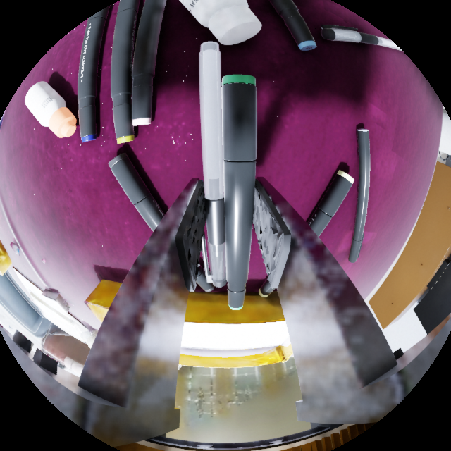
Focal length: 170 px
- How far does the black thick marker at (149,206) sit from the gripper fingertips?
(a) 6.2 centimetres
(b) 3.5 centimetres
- a
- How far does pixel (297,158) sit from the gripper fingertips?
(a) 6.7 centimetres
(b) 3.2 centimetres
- a
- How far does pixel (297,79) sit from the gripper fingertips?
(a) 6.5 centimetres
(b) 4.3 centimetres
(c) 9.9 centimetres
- c
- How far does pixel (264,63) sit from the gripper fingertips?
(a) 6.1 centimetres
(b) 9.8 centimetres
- b
